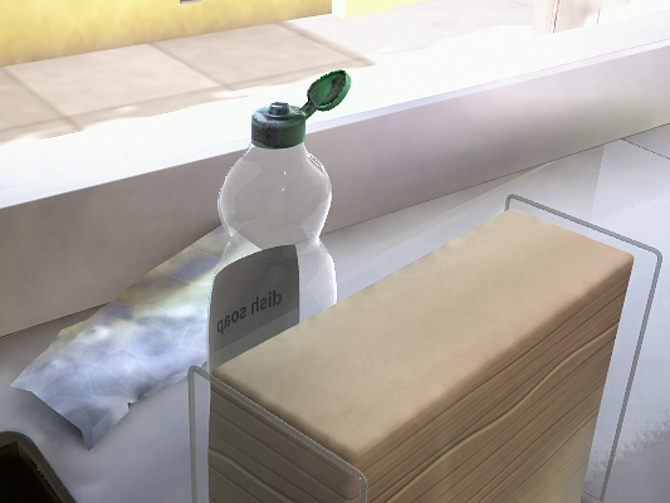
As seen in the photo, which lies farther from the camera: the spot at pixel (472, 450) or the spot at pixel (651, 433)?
the spot at pixel (651, 433)

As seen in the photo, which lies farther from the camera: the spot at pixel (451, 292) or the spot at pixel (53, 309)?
the spot at pixel (53, 309)

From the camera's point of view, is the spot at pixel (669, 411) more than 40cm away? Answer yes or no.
yes

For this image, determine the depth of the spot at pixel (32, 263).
70cm

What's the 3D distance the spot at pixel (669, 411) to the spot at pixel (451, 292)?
29cm

